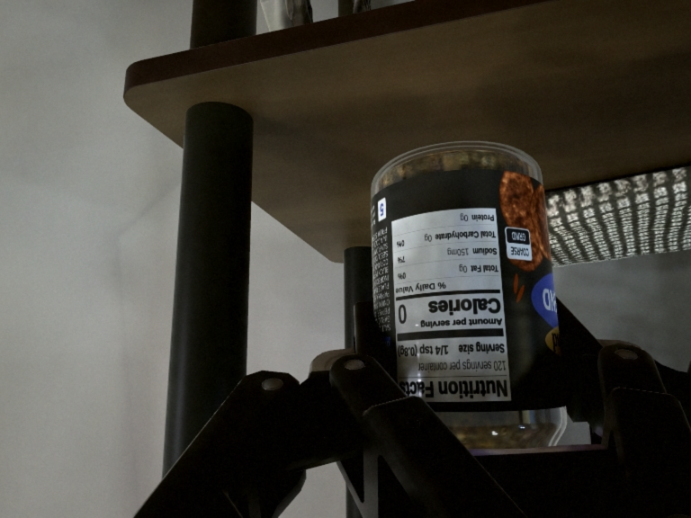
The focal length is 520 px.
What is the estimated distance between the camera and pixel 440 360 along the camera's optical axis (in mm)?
127

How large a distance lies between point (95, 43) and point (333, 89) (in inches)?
28.19

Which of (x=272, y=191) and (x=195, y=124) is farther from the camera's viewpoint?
(x=272, y=191)

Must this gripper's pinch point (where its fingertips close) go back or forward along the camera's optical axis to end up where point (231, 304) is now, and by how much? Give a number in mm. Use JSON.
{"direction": "forward", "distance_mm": 32}

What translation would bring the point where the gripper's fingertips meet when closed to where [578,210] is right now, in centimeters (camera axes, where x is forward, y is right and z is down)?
(13.9, 10.5, -4.9)

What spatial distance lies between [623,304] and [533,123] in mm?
336

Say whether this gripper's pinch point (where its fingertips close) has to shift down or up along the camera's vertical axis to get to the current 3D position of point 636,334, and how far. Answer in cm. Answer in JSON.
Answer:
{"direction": "down", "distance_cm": 5.3}

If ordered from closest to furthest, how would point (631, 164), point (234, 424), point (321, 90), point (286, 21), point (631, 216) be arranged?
point (234, 424) → point (321, 90) → point (631, 164) → point (631, 216) → point (286, 21)

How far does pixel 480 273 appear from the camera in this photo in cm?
12.9

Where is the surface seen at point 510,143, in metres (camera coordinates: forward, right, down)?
(0.260, 0.083, -0.058)

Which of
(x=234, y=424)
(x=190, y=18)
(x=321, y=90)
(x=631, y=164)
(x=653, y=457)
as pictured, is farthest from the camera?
(x=190, y=18)

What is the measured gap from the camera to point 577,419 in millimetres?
134

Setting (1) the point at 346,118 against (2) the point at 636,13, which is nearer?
(2) the point at 636,13

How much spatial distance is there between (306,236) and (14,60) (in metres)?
0.696

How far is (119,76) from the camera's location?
2.466ft

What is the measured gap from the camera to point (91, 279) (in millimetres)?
685

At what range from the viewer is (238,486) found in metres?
0.093

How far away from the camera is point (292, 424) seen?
0.113 meters

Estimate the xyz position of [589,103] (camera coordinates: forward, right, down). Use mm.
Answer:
(225, 107, -68)

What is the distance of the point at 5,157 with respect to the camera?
777 millimetres

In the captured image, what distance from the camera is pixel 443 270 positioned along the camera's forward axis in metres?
0.131

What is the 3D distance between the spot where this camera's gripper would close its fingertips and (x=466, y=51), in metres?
0.099

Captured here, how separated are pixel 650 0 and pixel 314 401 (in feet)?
0.537

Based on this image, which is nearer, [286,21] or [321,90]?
[321,90]

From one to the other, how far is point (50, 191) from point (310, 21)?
18.09 inches

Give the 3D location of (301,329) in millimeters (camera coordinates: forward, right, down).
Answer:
(589, -49, 79)
